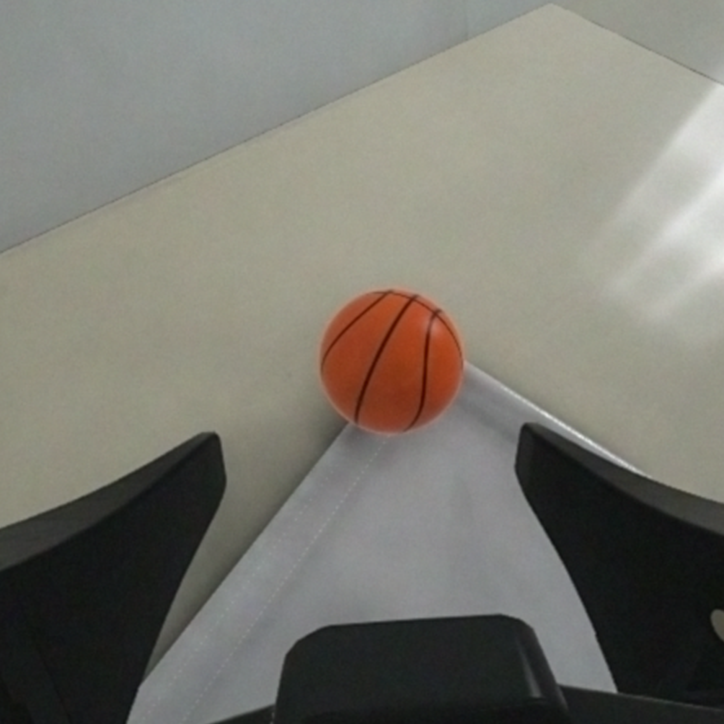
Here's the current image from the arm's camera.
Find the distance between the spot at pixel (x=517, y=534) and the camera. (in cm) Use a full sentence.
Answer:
In this image, the depth of the spot at pixel (x=517, y=534) is roughly 15.6 cm.
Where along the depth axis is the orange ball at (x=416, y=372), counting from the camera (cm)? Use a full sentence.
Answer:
Along the camera's viewing axis, the orange ball at (x=416, y=372) is 12.2 cm out.
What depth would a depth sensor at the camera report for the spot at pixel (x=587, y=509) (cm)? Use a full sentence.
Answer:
Measured from the camera, the spot at pixel (x=587, y=509) is 8.5 cm away.
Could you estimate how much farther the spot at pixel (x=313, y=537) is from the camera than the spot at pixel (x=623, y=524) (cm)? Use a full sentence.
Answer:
The difference in camera distance, the spot at pixel (x=313, y=537) minus the spot at pixel (x=623, y=524), is 8.6 cm.
